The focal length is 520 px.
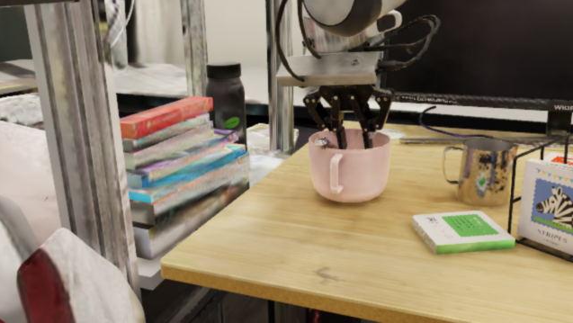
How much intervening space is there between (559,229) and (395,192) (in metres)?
0.26

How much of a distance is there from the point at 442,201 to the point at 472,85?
0.40m

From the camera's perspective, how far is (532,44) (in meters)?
1.03

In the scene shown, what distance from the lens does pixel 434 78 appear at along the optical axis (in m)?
1.11

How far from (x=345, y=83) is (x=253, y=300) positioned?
54.66 inches

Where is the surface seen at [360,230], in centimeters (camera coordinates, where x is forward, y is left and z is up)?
(69.4, -9.8, -9.2)

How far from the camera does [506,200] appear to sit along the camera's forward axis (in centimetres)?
76.3

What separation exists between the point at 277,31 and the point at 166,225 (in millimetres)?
355

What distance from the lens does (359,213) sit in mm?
747

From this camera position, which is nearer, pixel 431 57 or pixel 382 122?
pixel 382 122

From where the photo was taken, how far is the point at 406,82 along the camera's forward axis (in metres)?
1.13

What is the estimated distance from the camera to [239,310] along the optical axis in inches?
71.93

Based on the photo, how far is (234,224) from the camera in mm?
722

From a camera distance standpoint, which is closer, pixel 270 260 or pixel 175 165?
pixel 270 260

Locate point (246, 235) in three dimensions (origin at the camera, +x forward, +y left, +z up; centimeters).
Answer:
(68.9, 5.2, -9.8)

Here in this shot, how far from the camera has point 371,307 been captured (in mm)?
535

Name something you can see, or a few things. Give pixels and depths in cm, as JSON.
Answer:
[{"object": "book", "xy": [220, 156], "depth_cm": 89.0}, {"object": "silver milk jug", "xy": [477, 175], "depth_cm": 75.2}]

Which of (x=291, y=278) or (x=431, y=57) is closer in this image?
(x=291, y=278)
